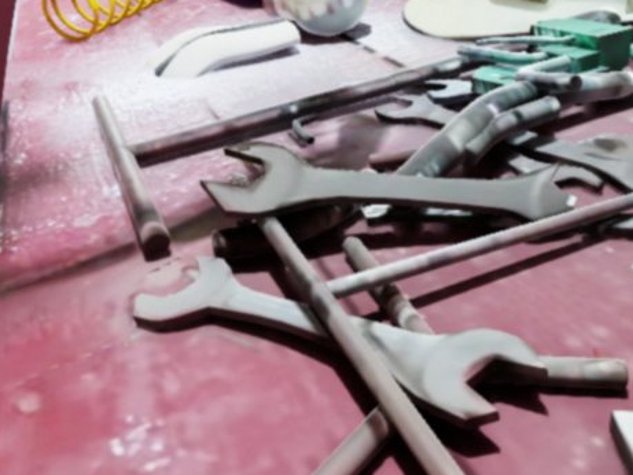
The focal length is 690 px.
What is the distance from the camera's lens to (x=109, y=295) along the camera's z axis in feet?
0.790

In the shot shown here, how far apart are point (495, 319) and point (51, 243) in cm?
17.7

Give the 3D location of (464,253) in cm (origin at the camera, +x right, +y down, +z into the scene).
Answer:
(4.6, 0.5, 21.5)

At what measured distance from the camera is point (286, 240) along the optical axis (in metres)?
0.225

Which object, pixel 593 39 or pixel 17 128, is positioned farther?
pixel 17 128

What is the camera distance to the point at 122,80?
463 mm

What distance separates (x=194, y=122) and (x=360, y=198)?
0.167m

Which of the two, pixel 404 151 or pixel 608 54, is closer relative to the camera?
pixel 404 151

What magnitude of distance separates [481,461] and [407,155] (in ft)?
0.522

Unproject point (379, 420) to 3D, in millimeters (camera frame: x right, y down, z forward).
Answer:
(15, 44, 166)

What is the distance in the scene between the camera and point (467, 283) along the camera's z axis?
0.729 feet

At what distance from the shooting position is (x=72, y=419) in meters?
0.190

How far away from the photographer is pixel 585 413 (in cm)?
17.1

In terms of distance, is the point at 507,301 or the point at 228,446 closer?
the point at 228,446

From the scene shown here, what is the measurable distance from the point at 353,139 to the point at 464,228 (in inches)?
3.89

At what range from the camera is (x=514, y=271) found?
22.5 centimetres

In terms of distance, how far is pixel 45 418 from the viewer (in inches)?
7.56
